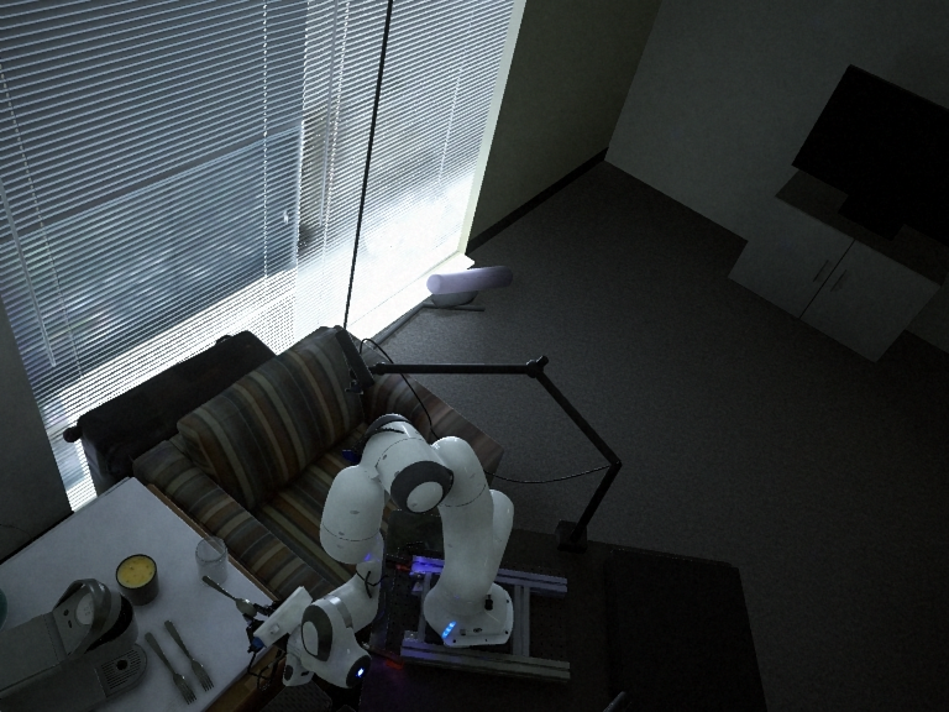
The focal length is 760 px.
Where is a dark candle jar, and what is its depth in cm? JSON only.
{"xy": [134, 567], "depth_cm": 180.1}
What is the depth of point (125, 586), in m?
1.76
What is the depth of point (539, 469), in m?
3.21
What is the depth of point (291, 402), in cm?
232.4
